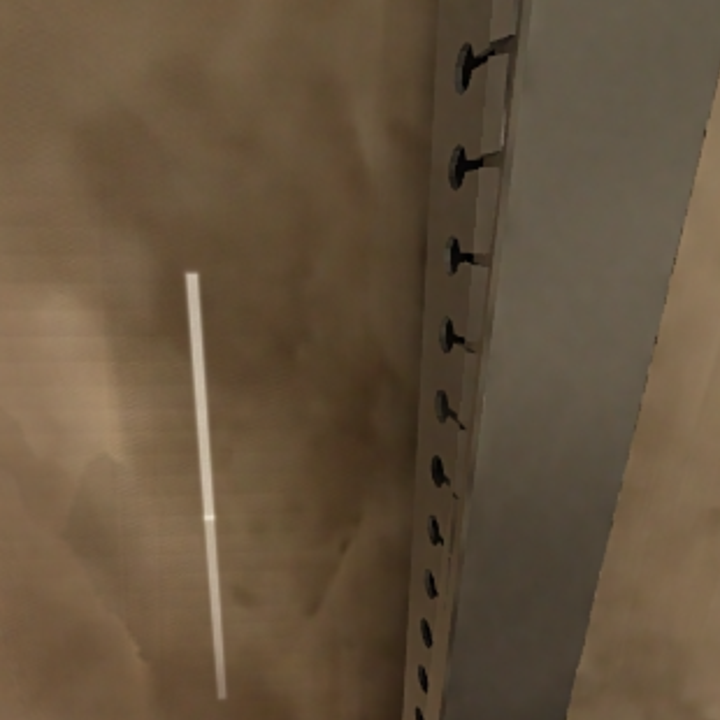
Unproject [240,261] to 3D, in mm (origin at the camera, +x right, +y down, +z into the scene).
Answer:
(-23, -15, 113)

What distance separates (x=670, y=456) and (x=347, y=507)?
0.243 ft

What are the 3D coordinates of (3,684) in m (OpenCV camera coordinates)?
(-0.086, 0.079, 0.118)

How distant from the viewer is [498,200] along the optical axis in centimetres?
7.6

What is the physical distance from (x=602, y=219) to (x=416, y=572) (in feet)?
0.21

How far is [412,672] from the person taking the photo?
0.355 ft

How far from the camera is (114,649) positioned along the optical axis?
0.398 feet

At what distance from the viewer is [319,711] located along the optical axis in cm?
13.2

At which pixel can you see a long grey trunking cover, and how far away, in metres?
(598, 108), 0.075 metres

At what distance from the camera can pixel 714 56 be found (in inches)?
2.98

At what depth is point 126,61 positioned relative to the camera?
4.18 inches

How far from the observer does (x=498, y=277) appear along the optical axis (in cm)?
7.7

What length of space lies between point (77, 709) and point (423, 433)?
11.1 centimetres

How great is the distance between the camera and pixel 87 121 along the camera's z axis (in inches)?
4.18

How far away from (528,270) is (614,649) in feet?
0.39
